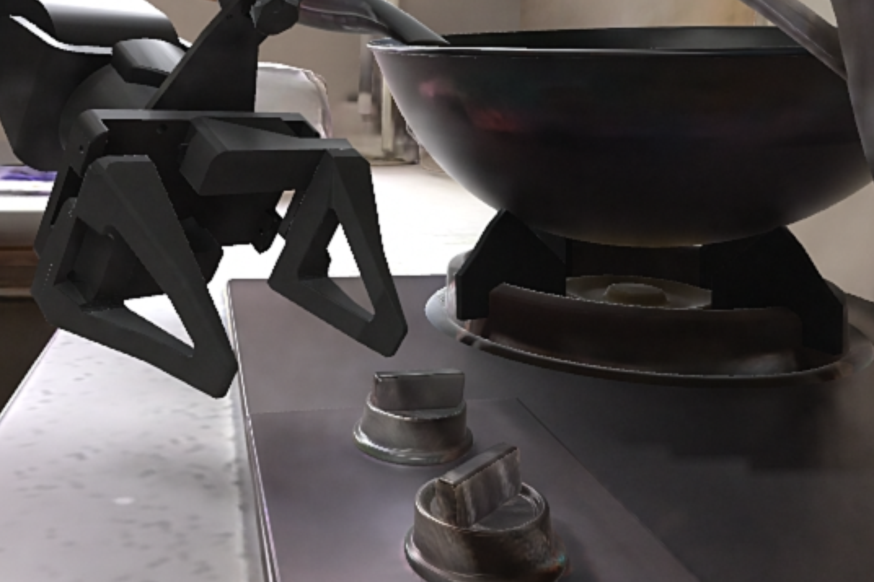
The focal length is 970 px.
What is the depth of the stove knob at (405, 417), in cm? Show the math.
True size ≈ 3.9 cm
Opposite edges: (360, 420), (466, 415)
Size in the image = √((466 - 360)² + (420 - 415)²) = 106 px
Depth = focal length · true size / size in the image = 970 · 3.9 / 106 = 35.7 cm
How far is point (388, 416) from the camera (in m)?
0.34
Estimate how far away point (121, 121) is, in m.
0.34
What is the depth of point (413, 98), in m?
0.49
